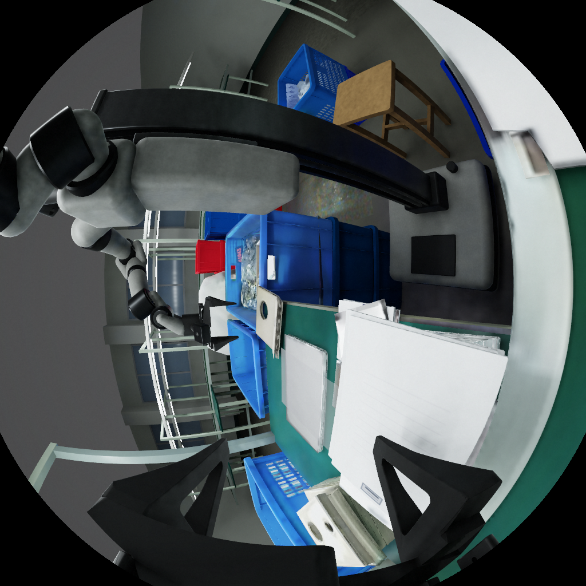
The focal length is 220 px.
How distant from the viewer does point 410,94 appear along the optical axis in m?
0.79

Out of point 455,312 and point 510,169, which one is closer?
point 510,169

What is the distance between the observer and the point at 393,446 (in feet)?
0.28

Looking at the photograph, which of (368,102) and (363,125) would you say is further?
(363,125)

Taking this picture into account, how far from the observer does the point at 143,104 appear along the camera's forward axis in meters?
0.23

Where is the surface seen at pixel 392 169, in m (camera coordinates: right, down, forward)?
(0.272, -0.340, 0.507)

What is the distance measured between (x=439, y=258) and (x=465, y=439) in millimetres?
788

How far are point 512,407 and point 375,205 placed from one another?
1.29 meters

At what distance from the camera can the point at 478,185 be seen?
0.51 m

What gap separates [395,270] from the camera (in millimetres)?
889

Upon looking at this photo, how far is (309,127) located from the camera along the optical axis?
383 mm

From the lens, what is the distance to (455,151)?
2.253 feet

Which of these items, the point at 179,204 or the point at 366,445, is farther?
the point at 179,204

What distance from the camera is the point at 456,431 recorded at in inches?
3.04

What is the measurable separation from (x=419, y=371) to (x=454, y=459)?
0.06m

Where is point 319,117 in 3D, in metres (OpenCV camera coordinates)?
(0.176, -1.163, 1.152)

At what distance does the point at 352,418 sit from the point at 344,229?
32.20 inches
